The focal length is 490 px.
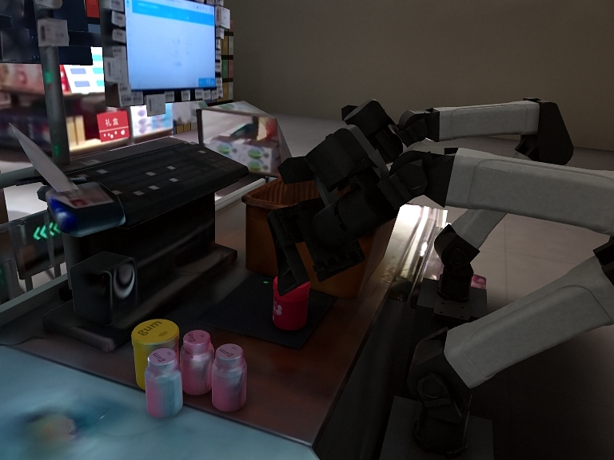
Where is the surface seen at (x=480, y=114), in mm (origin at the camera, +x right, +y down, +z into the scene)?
(316, -211, 887)

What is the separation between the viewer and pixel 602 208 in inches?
18.59

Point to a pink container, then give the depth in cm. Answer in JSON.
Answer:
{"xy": [165, 389], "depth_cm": 63.7}

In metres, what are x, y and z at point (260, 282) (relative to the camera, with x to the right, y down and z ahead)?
(-0.101, 0.113, 1.046)

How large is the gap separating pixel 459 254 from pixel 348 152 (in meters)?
0.507

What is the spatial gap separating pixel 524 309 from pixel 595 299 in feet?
0.229

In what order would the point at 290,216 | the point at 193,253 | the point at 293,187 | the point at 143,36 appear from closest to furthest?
the point at 290,216 < the point at 143,36 < the point at 193,253 < the point at 293,187

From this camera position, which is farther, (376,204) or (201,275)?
(201,275)

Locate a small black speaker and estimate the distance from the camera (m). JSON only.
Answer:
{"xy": [94, 299], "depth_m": 0.797}

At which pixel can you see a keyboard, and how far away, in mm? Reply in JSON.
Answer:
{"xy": [197, 164], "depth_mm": 995}

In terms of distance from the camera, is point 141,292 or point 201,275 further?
point 201,275

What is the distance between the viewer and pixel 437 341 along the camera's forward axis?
0.626 metres

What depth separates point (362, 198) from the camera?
55.2 cm

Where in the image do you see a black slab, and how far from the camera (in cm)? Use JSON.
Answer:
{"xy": [245, 306], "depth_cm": 94.7}

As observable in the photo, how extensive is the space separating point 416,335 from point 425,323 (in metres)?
0.036

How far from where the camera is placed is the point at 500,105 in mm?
894

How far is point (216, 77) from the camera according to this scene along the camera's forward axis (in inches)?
44.45

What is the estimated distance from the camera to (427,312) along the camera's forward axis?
1.000 m

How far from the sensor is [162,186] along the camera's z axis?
0.858 m

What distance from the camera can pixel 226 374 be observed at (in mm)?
651

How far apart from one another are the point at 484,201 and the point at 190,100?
2.424ft
